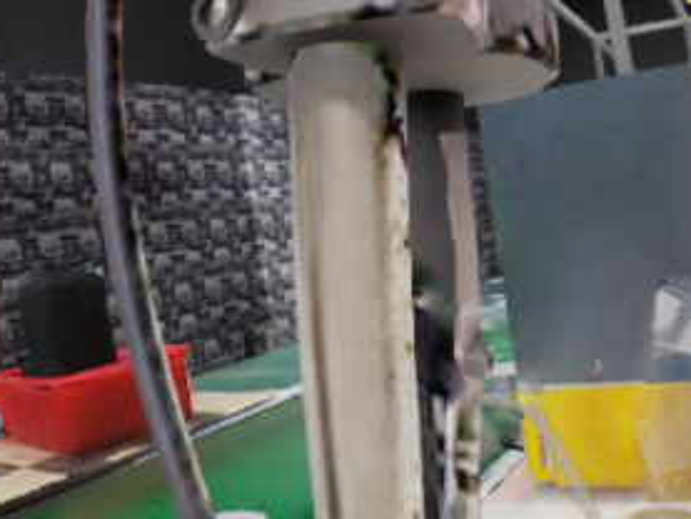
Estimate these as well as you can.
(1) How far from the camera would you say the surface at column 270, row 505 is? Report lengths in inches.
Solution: Seen from the camera, the surface at column 270, row 505 lies at a depth of 20.8in.
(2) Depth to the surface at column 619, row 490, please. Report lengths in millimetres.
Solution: Along the camera's viewing axis, the surface at column 619, row 490 is 398mm out.
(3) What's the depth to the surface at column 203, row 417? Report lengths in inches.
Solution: The surface at column 203, row 417 appears at a camera distance of 34.1in.
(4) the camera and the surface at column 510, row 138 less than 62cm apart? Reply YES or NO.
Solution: YES
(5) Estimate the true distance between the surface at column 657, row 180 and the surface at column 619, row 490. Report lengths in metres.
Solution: The distance from the surface at column 657, row 180 to the surface at column 619, row 490 is 0.199m.
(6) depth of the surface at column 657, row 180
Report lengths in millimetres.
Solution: From the lens, the surface at column 657, row 180 is about 372mm away.
